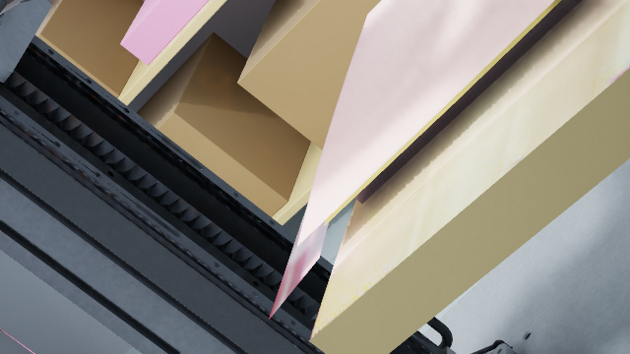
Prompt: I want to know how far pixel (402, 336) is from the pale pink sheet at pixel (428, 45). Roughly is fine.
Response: Approx. 15 centimetres

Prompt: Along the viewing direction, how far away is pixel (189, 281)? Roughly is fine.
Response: Approx. 142 centimetres

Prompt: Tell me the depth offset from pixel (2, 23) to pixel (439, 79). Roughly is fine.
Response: Approx. -68 centimetres

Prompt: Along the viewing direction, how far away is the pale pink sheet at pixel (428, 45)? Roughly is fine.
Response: Approx. 76 centimetres

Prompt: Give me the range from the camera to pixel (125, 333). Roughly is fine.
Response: Approx. 148 centimetres

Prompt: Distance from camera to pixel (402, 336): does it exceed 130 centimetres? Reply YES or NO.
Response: NO

